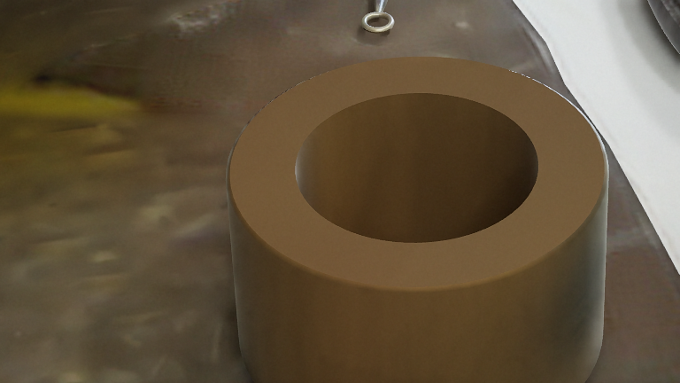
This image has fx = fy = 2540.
Depth to the steel eye screw near (378,3), please.
69.5 cm
Depth to the spot at (57,85), please.
67.5 cm
Depth to the spot at (637,293), please.
60.1 cm
Depth to the spot at (589,221), please.
54.7 cm
Depth to the spot at (513,33), please.
68.6 cm
Depth to the spot at (231,156), please.
56.9 cm
The spot at (152,295) — depth?
60.7 cm
